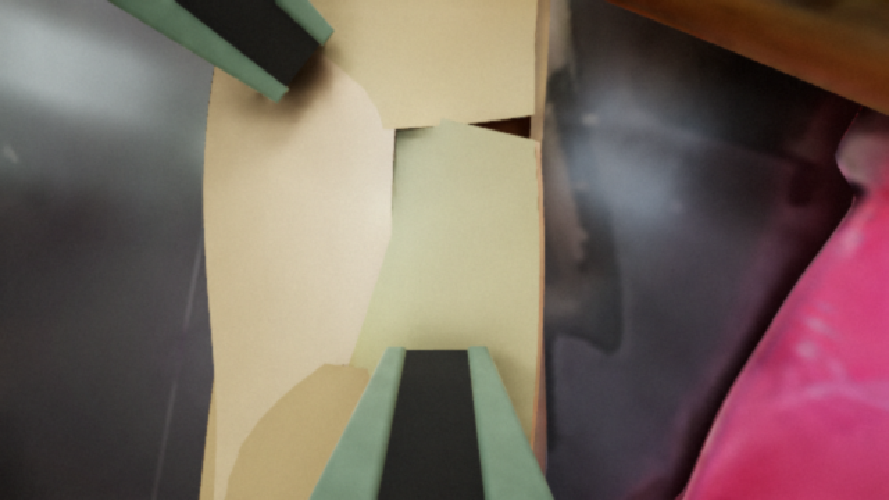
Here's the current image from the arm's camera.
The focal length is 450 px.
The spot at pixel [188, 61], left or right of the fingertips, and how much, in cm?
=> Around 16.4 cm to the left.
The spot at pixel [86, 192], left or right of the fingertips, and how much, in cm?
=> Around 24.5 cm to the left.
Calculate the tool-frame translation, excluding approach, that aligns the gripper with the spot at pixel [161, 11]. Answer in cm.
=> Go 5.6 cm to the left and 8.2 cm up.
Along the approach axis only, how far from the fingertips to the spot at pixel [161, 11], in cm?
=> Approx. 1.0 cm.
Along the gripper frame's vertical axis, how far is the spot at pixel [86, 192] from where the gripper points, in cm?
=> You'd move 2.5 cm up.
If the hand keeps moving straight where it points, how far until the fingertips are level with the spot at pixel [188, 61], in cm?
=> About 22.1 cm.
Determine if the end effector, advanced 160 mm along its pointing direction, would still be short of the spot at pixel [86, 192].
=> yes
